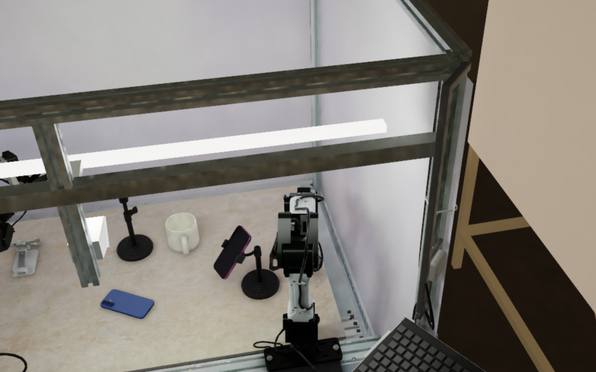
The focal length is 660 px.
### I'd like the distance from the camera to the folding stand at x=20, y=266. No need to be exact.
I'd say 2.0 m.

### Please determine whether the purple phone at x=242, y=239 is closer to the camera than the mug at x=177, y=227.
Yes.

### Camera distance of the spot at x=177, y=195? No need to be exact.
Its depth is about 2.3 m.

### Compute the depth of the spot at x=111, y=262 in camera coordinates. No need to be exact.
Somewhere near 2.1 m.

